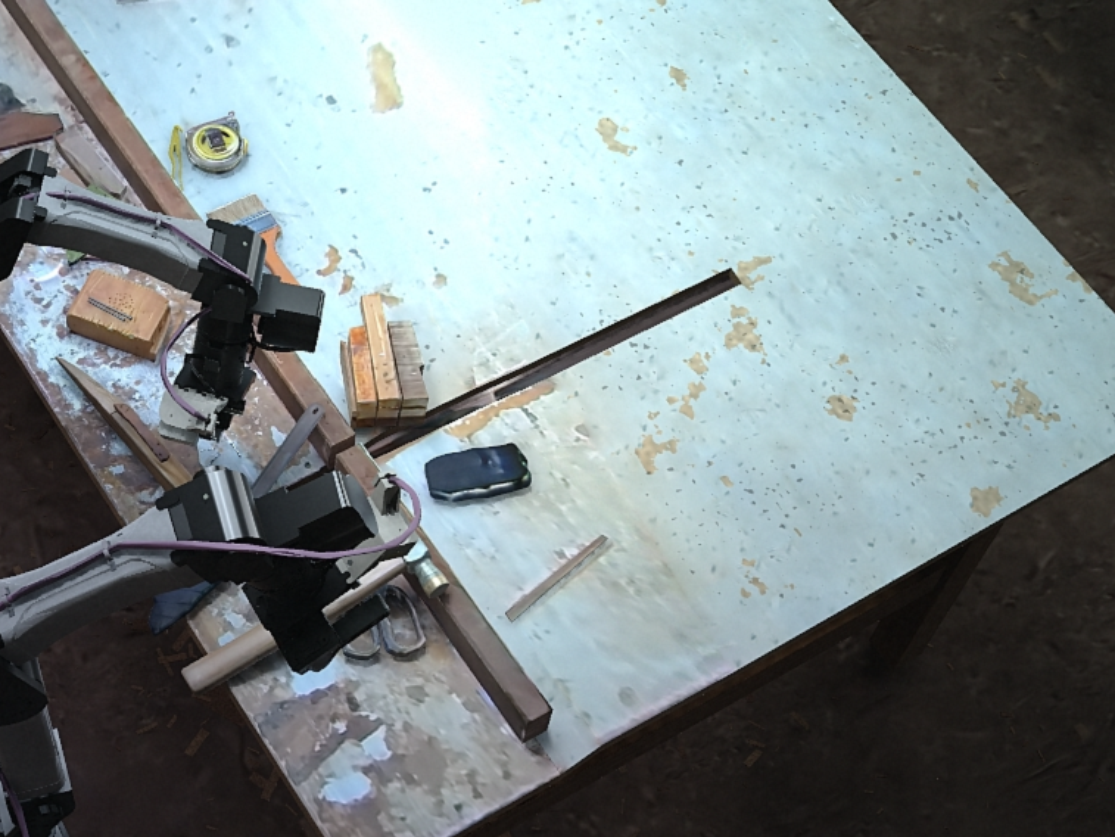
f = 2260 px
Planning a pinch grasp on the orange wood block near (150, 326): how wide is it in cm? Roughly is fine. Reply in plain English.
The true width of the orange wood block near (150, 326) is 11 cm.

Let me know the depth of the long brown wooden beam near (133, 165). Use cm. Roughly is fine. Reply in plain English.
From where the picture was taken, the long brown wooden beam near (133, 165) is about 271 cm away.

